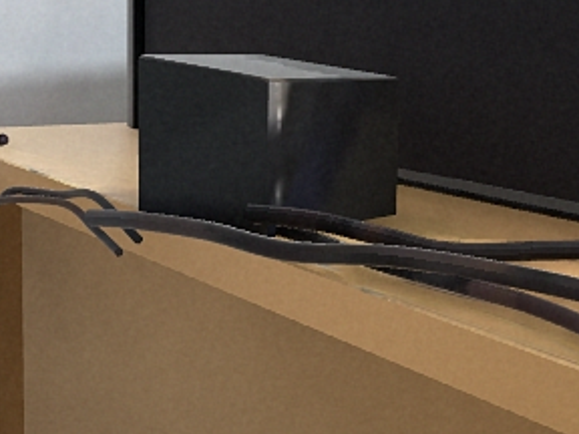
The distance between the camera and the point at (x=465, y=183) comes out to 0.629 m.
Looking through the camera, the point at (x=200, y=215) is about 0.558 m away.
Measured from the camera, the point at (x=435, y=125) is 0.642 m away.
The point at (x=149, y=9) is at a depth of 0.820 m.
